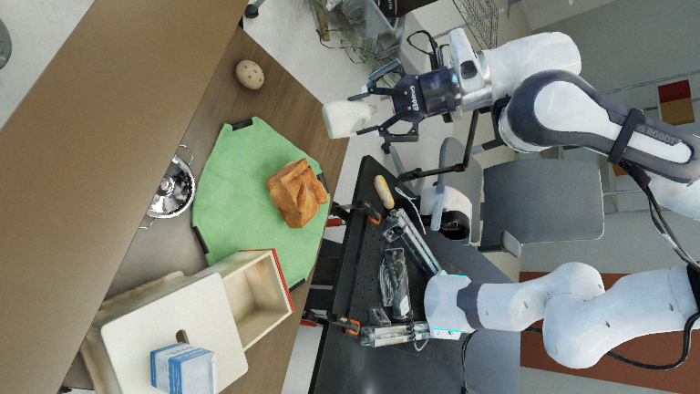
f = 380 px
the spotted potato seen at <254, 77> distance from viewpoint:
70.0 cm
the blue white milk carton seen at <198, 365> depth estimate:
39.2 cm
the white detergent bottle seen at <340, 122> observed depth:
64.1 cm
